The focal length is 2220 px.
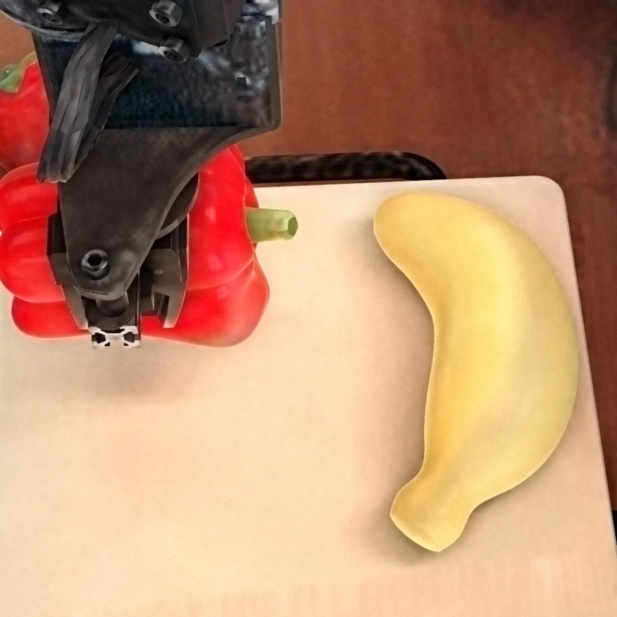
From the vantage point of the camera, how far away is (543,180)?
22.49 inches

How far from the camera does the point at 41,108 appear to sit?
668 millimetres

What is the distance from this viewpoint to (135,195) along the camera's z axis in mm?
435

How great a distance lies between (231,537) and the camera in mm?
516

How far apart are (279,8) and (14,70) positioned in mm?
281

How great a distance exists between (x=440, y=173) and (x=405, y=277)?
0.096 m

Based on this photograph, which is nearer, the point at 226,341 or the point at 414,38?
the point at 226,341

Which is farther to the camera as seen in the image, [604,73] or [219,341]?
[604,73]

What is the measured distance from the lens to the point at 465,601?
1.662 feet

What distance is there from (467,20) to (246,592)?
284 mm

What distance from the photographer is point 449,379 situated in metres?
0.508

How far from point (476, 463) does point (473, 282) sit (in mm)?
45

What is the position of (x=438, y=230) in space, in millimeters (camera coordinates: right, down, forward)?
(31, -19, 533)

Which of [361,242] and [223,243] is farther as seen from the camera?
[361,242]

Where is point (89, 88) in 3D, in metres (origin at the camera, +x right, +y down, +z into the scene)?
(-0.039, -0.039, 0.391)

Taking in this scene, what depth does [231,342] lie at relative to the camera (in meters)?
0.506

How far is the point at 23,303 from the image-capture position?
0.501 meters
